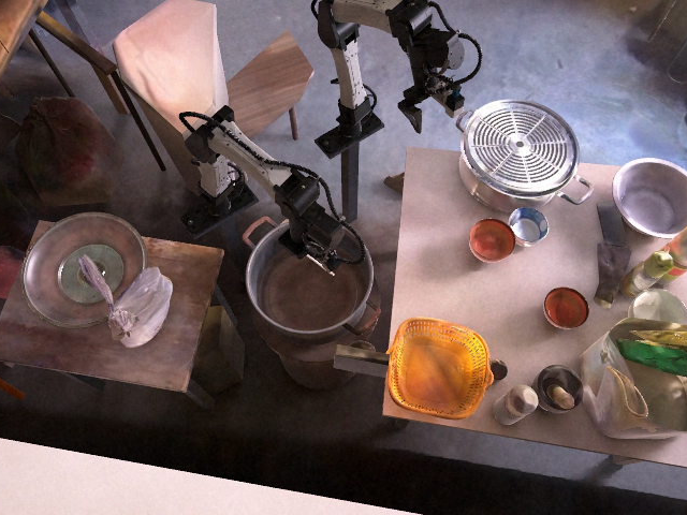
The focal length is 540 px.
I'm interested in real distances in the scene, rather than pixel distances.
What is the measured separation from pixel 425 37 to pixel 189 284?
2.783ft

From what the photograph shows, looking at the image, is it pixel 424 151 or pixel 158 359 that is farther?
pixel 424 151

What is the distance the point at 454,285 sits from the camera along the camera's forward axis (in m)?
1.43

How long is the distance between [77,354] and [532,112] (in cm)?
140.3

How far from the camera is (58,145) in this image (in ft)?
6.67

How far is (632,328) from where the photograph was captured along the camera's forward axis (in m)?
1.22

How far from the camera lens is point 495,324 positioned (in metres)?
1.38

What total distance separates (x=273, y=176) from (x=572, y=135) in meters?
0.92

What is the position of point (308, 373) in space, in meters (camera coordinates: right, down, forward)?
(-0.106, 0.355, 1.646)

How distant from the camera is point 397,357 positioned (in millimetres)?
1304

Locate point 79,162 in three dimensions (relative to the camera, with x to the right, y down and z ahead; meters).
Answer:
(-0.985, -0.356, 2.052)

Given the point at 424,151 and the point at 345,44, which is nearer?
the point at 345,44

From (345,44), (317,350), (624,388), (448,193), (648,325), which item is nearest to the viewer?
(624,388)

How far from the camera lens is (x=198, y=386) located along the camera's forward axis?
5.281 feet

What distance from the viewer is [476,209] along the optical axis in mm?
1533

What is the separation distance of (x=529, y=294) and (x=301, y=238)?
64.3 centimetres

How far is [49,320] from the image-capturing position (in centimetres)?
133.6
